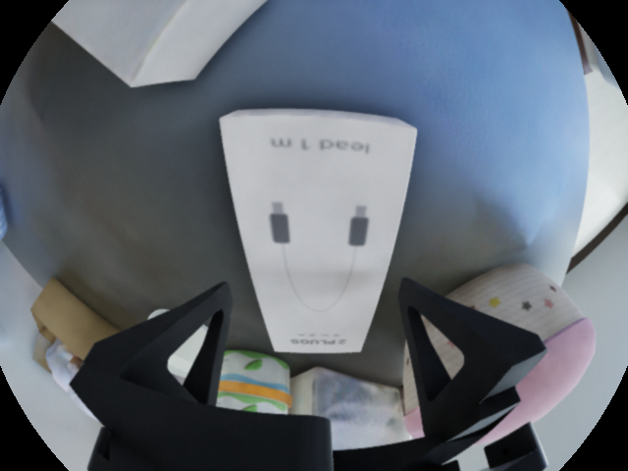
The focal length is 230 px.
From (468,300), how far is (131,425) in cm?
20.3

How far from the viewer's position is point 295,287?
12.8 centimetres

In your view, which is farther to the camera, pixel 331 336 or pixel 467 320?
pixel 331 336

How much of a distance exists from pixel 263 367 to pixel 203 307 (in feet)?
0.56

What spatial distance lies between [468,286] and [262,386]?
0.703ft

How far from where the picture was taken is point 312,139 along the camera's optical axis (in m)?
0.08

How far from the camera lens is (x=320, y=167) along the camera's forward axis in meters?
0.09

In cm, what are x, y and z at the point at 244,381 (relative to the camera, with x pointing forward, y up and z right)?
(19.7, -14.6, -6.9)

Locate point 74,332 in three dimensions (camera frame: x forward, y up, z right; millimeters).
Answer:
(171, -127, -315)

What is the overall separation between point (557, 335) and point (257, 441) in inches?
6.92

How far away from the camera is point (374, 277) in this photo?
124 millimetres

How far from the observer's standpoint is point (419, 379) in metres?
0.08

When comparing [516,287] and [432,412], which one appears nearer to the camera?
[432,412]

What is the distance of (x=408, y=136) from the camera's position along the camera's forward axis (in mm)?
78

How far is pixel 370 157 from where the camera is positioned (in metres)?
0.08

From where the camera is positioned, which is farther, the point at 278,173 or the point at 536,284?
the point at 536,284

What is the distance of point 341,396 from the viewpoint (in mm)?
235
